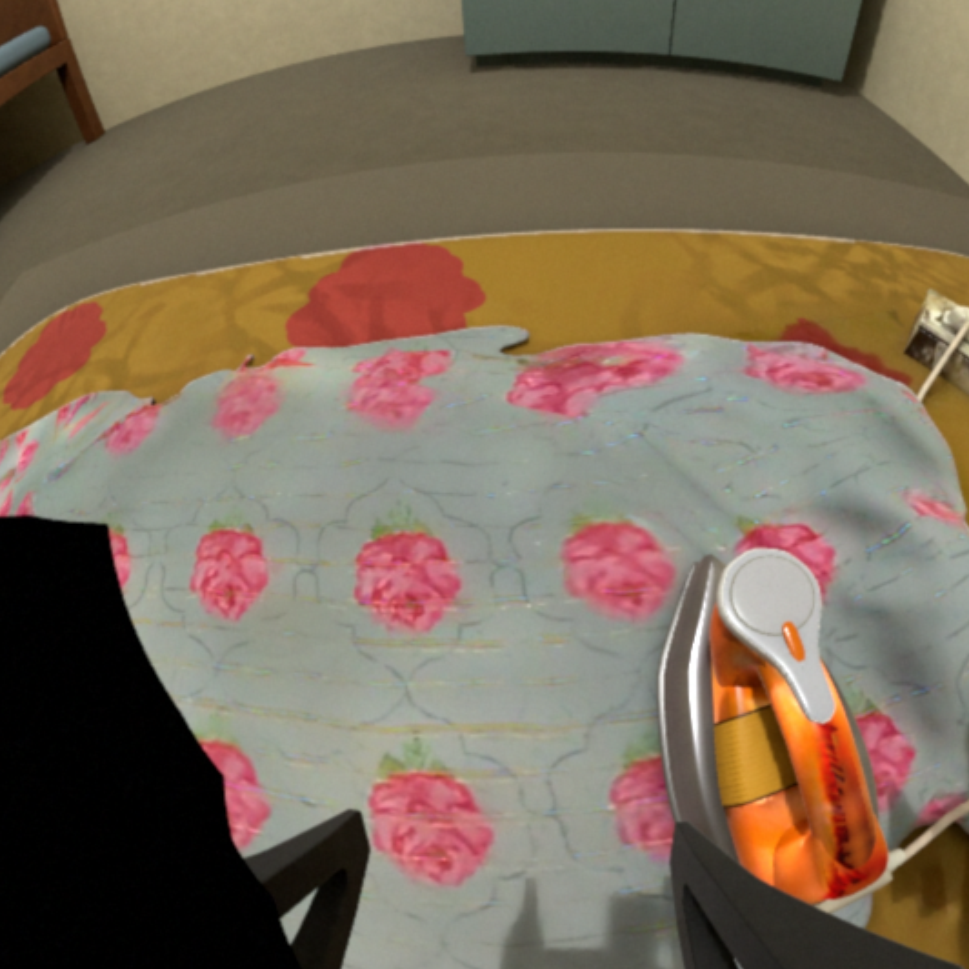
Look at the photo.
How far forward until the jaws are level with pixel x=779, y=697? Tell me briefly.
Pixel x=779, y=697: 0.115 meters.
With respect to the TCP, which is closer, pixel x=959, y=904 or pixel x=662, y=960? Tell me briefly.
Pixel x=662, y=960.
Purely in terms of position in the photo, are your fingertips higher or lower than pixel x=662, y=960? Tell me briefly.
In the photo, the fingertips appear higher than pixel x=662, y=960.
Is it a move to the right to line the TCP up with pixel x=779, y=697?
Yes.
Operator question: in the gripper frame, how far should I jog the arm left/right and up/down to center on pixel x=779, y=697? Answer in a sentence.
Move the gripper 0.107 meters to the right and 0.031 meters down.
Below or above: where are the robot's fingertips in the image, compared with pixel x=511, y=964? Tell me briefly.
The robot's fingertips appear above pixel x=511, y=964 in the image.
